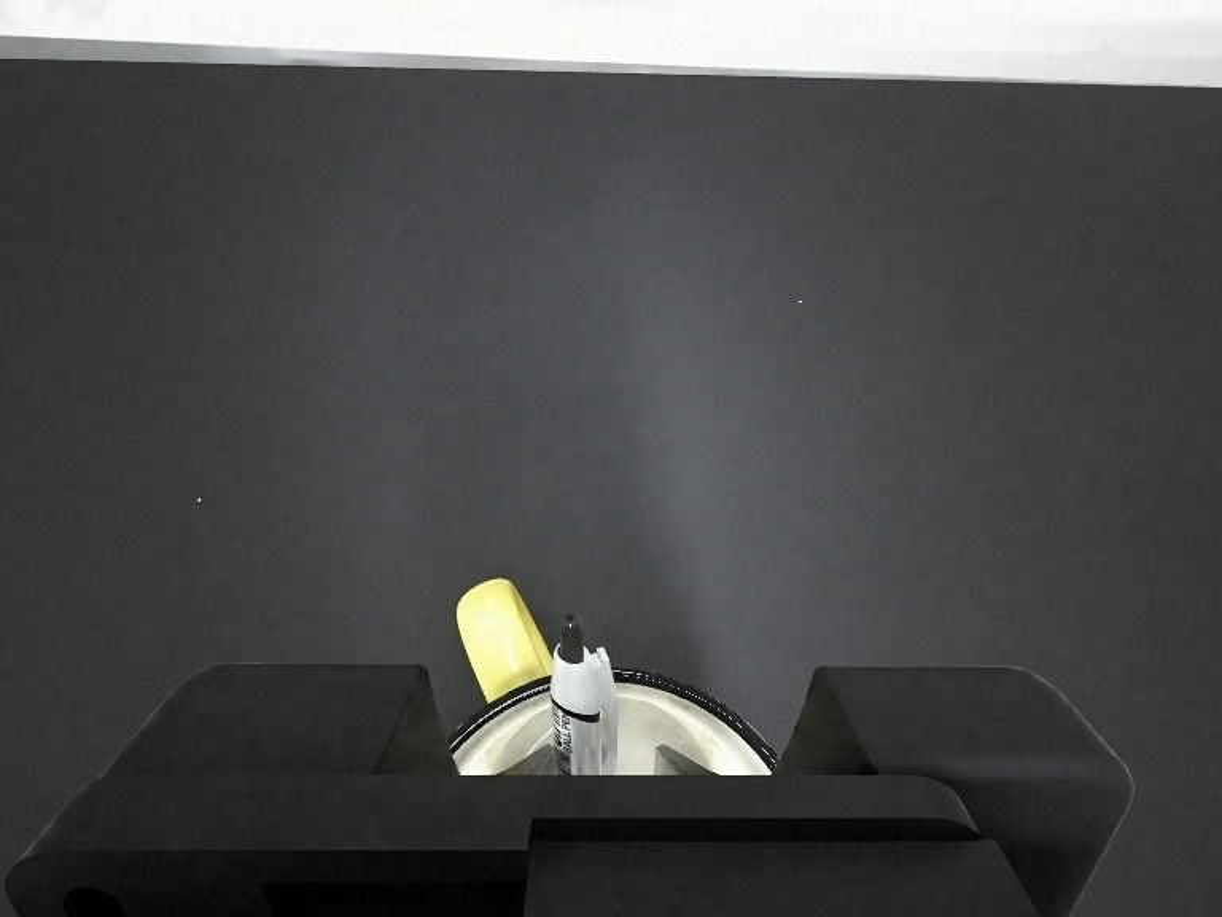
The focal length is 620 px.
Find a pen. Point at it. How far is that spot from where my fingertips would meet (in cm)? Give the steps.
Where the fingertips would meet: pixel (605, 759), depth ≈ 15.2 cm
Pen: pixel (570, 715), depth ≈ 12.9 cm
Ahead = object depth - fingertip depth = 12.9 - 15.2 = -2.3 cm
Right of the fingertips ≈ -0.7 cm
Down from the fingertips ≈ -2.0 cm
Total distance = sqrt(ahead^2 + right^2 + down^2) = sqrt((-2.3)^2 + (-0.7)^2 + (-2.0)^2) = 3.1 cm
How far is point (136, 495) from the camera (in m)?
0.24
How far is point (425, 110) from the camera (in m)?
0.30
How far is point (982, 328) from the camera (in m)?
0.27
